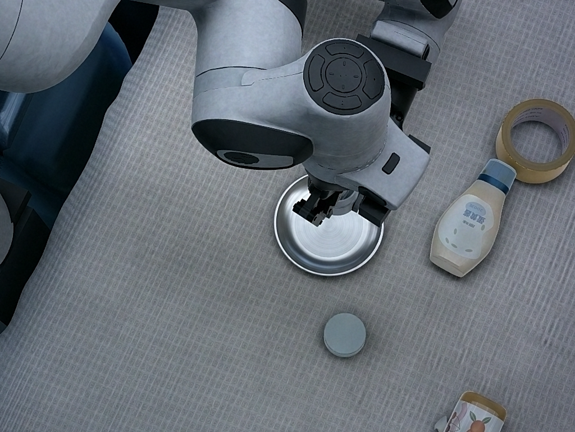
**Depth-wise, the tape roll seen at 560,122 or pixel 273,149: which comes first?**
pixel 273,149

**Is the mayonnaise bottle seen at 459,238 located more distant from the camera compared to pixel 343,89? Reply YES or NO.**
YES

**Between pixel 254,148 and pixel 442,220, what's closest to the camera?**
pixel 254,148

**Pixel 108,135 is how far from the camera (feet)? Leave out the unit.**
5.5

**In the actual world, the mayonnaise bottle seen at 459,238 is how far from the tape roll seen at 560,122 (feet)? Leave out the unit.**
0.7

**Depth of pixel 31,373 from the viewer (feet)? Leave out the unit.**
5.2

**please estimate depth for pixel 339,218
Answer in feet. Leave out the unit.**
5.4

